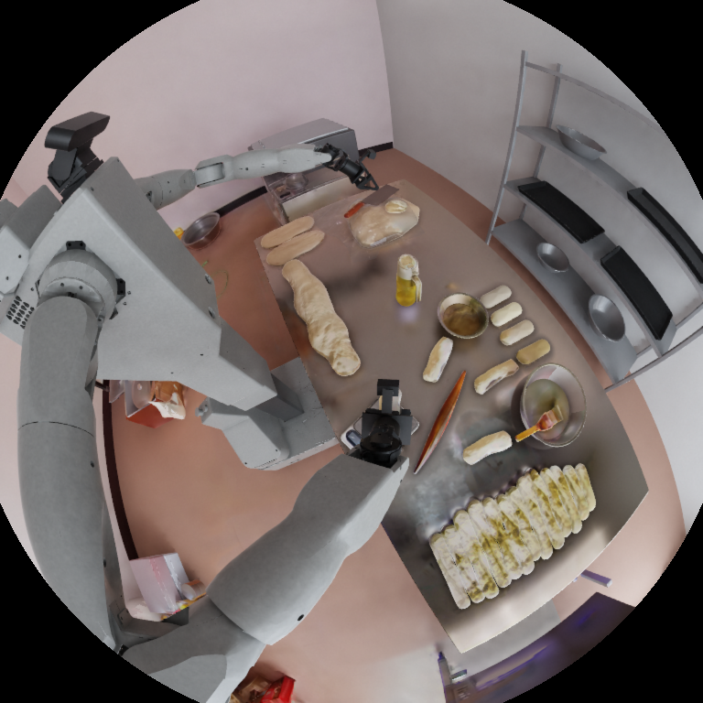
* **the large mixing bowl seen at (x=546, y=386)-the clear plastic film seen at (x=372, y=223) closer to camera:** large mixing bowl
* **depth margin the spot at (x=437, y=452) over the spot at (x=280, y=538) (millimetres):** 411
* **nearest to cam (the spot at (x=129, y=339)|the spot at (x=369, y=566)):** spot at (x=129, y=339)
